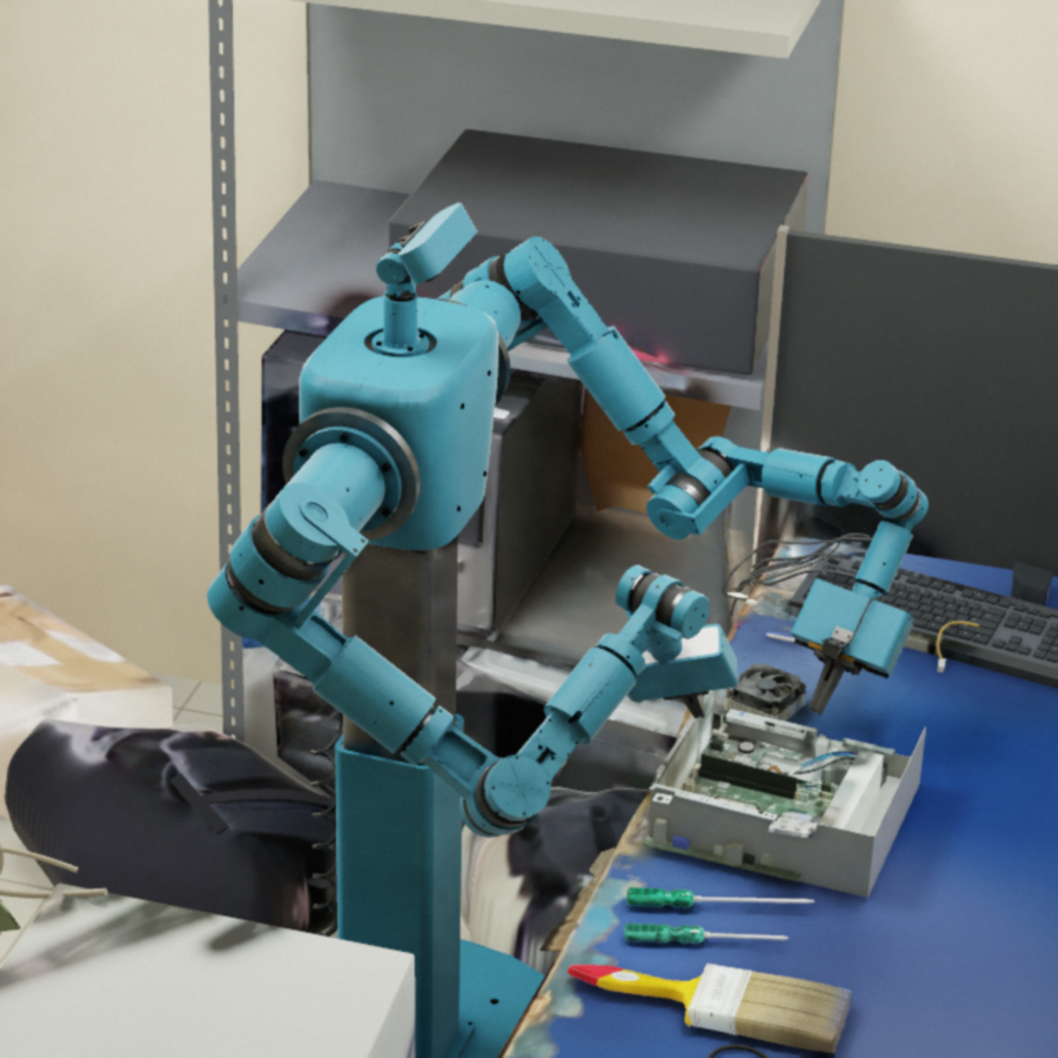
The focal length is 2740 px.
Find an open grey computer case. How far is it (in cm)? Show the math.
Position in the image: (750, 825)
Edges: (664, 760), (904, 814)
Size in the image = √((904 - 664)² + (814 - 760)²) = 246 px
Physical size ≈ 31.8 cm
Depth = focal length · physical size / size in the image = 2740 · 31.8 / 246 = 354.2 cm
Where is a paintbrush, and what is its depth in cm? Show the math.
Position in the image: (763, 998)
Edges: (568, 967), (844, 1022)
Size in the image = √((844 - 568)² + (1022 - 967)²) = 281 px
Physical size ≈ 33.3 cm
Depth = focal length · physical size / size in the image = 2740 · 33.3 / 281 = 324.7 cm
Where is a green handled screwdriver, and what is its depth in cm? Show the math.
Position in the image: (641, 900)
Edges: (626, 896), (809, 902)
Size in the image = √((809 - 626)² + (902 - 896)²) = 183 px
Physical size ≈ 22.8 cm
Depth = focal length · physical size / size in the image = 2740 · 22.8 / 183 = 341.4 cm
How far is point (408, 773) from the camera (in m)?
3.658
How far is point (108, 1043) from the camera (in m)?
2.725
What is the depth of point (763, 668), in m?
3.825
